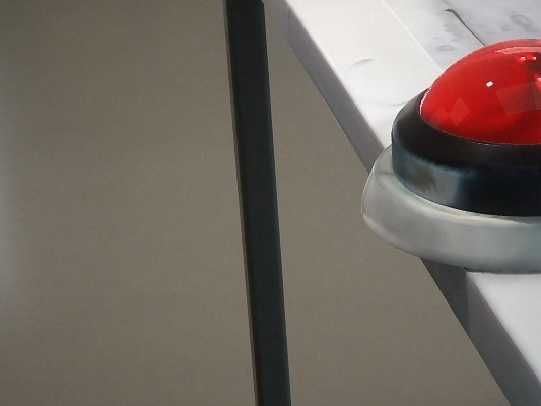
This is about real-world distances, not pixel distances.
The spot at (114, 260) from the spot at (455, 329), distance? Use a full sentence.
Measured point to point, the spot at (114, 260) and the spot at (455, 329) are 54cm apart.

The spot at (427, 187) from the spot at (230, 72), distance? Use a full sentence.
Going straight from the spot at (427, 187) to the spot at (230, 72) covers 71cm.

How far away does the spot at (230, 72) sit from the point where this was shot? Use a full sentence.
The z-distance from the camera to the spot at (230, 72) is 127cm.

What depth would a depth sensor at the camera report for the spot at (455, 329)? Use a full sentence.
Measured from the camera, the spot at (455, 329) is 202cm away.

